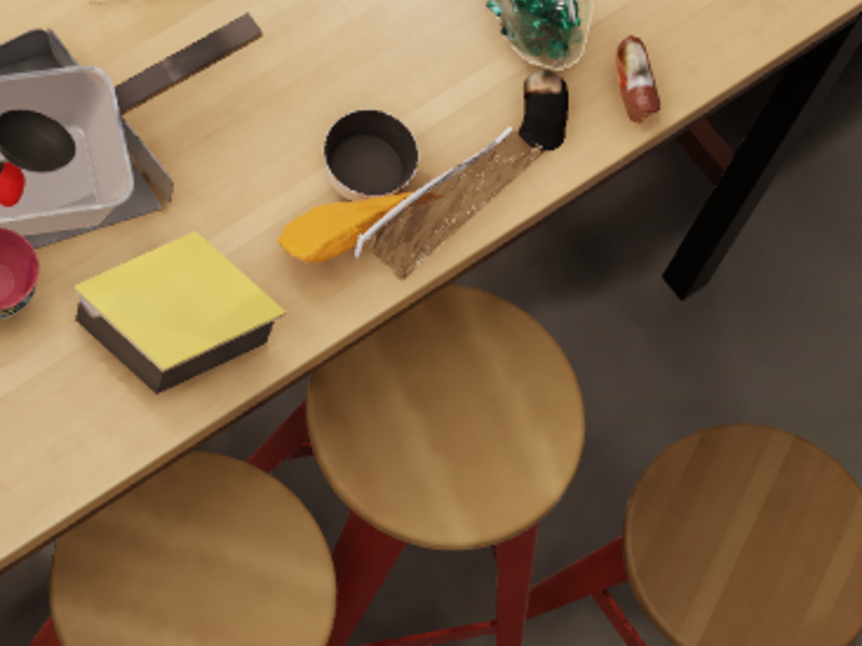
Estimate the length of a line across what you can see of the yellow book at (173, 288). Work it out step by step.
Physical size: about 13.0 cm
Edge pixels: (155, 249), (204, 354)
Apparent size = sqrt((204 - 155)^2 + (354 - 249)^2) = 116 px
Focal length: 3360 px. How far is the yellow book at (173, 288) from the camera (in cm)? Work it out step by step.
Depth = focal length * physical size / apparent size = 3360 * 13.0 / 116 = 376.6 cm
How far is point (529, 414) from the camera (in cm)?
399.8
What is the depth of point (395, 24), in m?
3.86
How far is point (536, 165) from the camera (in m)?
3.80
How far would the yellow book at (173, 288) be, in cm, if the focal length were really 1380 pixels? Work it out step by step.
Depth = focal length * physical size / apparent size = 1380 * 13.0 / 116 = 154.7 cm
